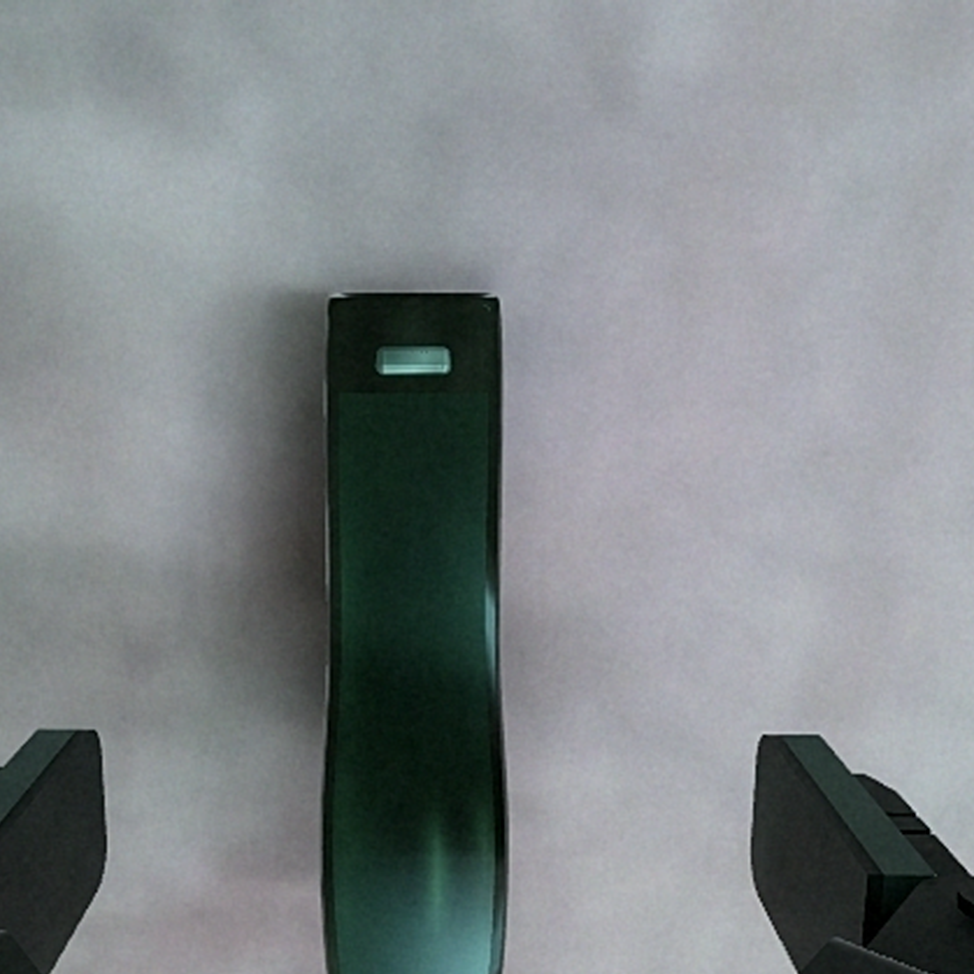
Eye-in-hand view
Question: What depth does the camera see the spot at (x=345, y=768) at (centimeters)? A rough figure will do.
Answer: 16 centimetres

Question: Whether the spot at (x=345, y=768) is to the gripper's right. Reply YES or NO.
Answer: NO

